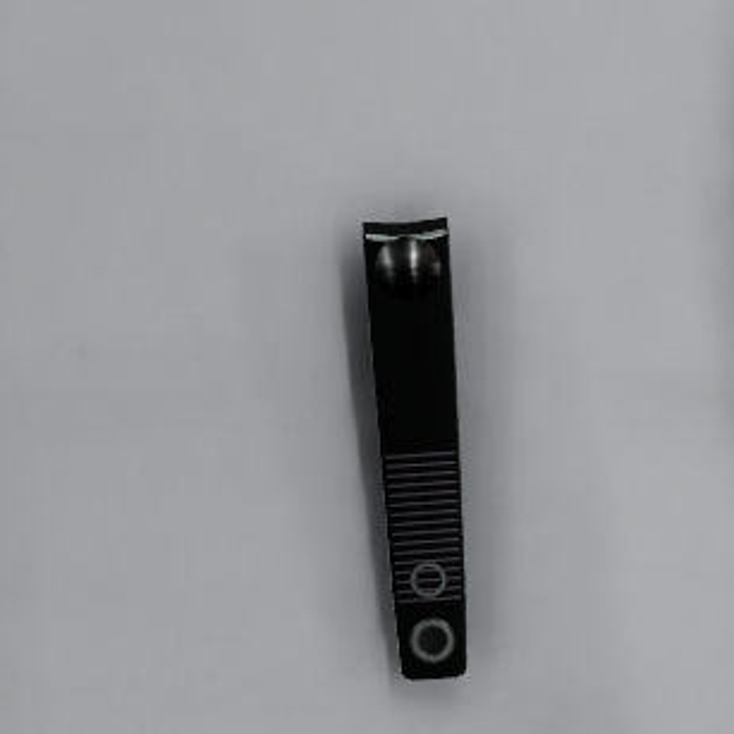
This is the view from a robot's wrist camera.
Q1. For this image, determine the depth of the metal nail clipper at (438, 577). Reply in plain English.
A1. Close to 0.184 m.

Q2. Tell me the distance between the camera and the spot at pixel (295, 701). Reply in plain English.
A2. 0.191 m, roughly.

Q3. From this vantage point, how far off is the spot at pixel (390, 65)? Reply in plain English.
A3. About 0.200 m from the camera.

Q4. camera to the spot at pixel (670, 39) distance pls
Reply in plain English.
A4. The camera is 0.199 m from the spot at pixel (670, 39).

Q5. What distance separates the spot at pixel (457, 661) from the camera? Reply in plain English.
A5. Around 0.184 m.

